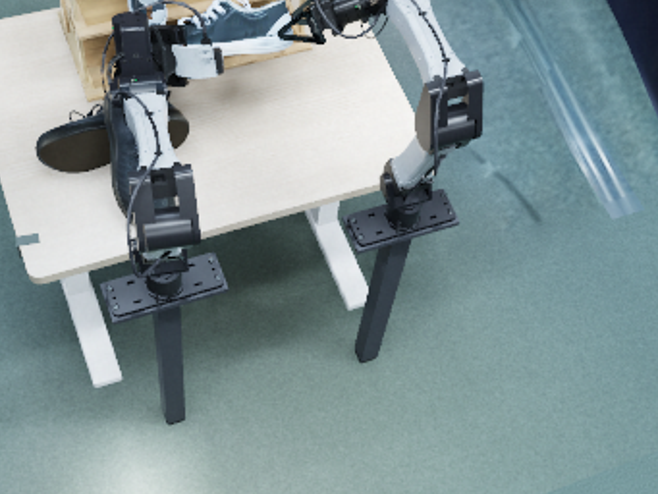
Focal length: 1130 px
How far are the black sneaker at (x=62, y=145) and pixel (x=431, y=76) from each other? (in m) Roughly is fine. Answer in a sentence.
Answer:
A straight line from the black sneaker at (x=62, y=145) to pixel (x=431, y=76) would be 0.7 meters long.
How far are pixel (x=174, y=137) and pixel (x=176, y=70) from each other? (in m) Roughly is fine. Answer in a sentence.
Answer:
A straight line from pixel (x=174, y=137) to pixel (x=176, y=70) would be 0.3 meters long.
How far are pixel (x=161, y=193) and pixel (x=203, y=24) from each other? (in m) Roughly is fine. Answer in a sentence.
Answer:
A straight line from pixel (x=161, y=193) to pixel (x=203, y=24) would be 0.4 meters long.
How far are pixel (x=178, y=184) and pixel (x=182, y=265) from each other? (in m) Roughly is fine. Answer in a sentence.
Answer:
A straight line from pixel (x=178, y=184) to pixel (x=182, y=265) would be 0.3 meters long.
What is the depth separation between pixel (x=203, y=24) and pixel (x=174, y=137), the farther of the two? (in m) Roughly is fine. Answer in a sentence.
Answer:
The additional distance from the camera to pixel (x=174, y=137), beyond pixel (x=203, y=24), is 0.3 meters.
The black sneaker at (x=62, y=145): more than 4.7 meters from the lens or not?
Answer:
No
Need depth of pixel (x=178, y=184) from the camera. (in m) Roughly is fine. Answer in a sentence.
Answer:
In camera coordinates, pixel (x=178, y=184) has a depth of 1.6 meters.
the depth at pixel (x=182, y=265)? (in m) Roughly is fine. Answer in a sentence.
Answer:
From the lens, pixel (x=182, y=265) is about 1.9 meters away.
